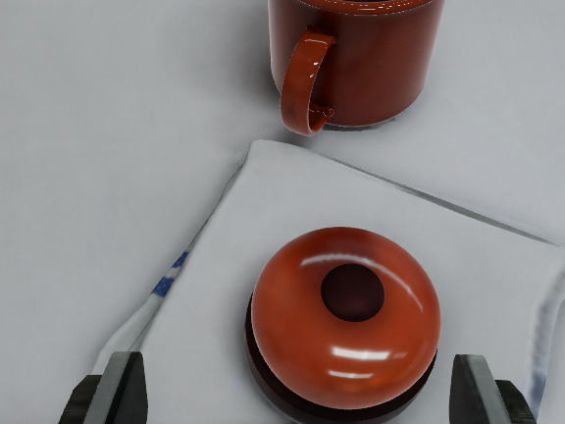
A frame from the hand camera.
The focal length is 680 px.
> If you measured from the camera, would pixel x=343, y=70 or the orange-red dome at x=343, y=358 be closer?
the orange-red dome at x=343, y=358
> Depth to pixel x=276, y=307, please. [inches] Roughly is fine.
9 inches
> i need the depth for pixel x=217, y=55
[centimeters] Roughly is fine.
36 centimeters
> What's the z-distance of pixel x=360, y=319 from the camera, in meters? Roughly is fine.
0.21 meters
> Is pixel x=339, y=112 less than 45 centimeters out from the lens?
yes
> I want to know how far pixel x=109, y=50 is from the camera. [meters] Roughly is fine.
0.36 meters
